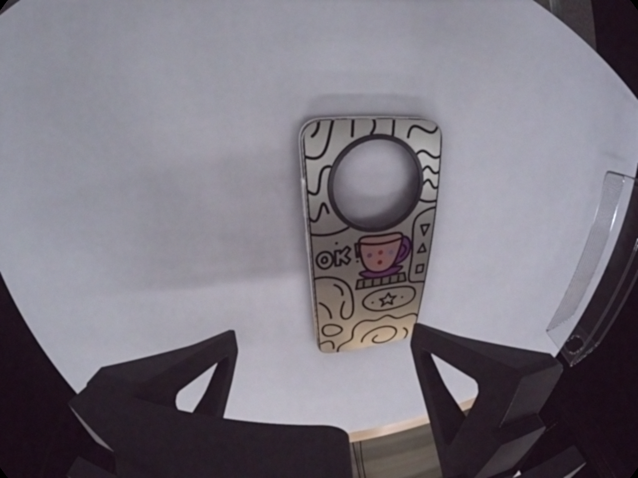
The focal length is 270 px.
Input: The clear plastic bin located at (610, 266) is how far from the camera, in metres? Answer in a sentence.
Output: The distance between the lens and the clear plastic bin located at (610, 266) is 0.180 m.
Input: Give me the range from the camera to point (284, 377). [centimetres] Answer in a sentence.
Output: From the lens, point (284, 377) is about 21.8 cm away.
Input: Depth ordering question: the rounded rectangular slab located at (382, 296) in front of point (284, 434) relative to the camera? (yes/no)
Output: No
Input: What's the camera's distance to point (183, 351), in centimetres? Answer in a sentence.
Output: From where the picture was taken, point (183, 351) is about 8.3 cm away.
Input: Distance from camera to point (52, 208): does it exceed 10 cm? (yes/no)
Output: Yes
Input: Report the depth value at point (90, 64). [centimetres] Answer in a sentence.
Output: In camera coordinates, point (90, 64) has a depth of 9.1 cm.
